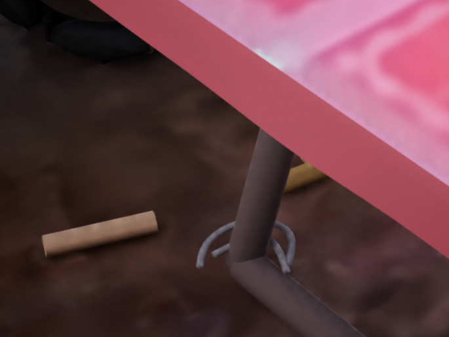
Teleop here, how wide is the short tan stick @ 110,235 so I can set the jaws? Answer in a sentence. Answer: That'd be about 11 mm.
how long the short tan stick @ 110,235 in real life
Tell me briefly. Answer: Around 56 mm long.
